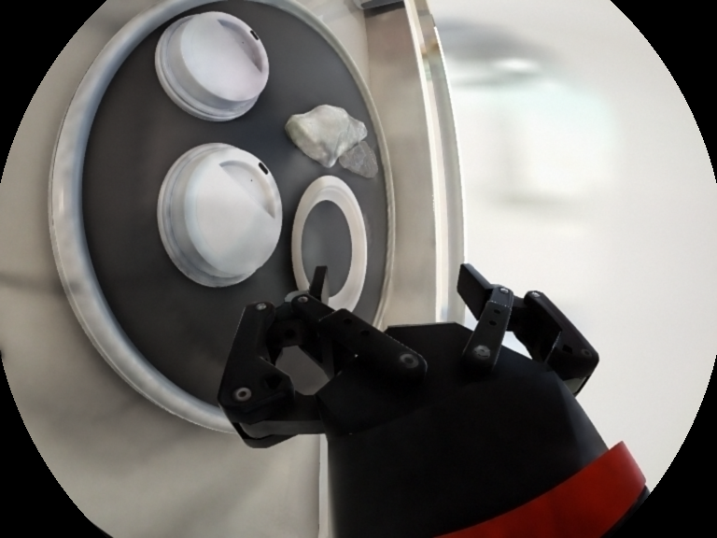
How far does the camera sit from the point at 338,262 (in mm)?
281

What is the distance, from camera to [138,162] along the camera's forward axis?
8.6cm

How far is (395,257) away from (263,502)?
43.1cm

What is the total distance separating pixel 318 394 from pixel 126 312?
103 millimetres

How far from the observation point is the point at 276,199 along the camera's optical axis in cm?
16.3

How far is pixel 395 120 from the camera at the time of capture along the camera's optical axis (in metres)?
0.424

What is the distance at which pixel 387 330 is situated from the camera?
0.096 metres

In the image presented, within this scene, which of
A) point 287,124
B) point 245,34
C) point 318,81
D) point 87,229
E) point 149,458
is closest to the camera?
point 87,229

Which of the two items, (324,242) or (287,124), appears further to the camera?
(324,242)

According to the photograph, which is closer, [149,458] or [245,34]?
[149,458]

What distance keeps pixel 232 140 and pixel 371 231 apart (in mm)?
252

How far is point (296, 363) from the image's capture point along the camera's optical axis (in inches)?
8.35

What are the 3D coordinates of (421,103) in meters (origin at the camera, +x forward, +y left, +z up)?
(0.397, -0.118, 0.311)

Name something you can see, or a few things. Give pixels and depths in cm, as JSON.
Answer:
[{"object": "white cup lid", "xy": [191, 49], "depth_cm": 8.1}, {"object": "crumpled tissue", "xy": [327, 142], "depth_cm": 22.5}]

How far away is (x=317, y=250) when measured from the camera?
24.3cm

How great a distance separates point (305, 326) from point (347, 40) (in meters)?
0.492

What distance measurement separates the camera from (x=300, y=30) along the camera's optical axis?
0.598 feet

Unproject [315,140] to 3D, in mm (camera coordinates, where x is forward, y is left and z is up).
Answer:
(213, 40, 119)
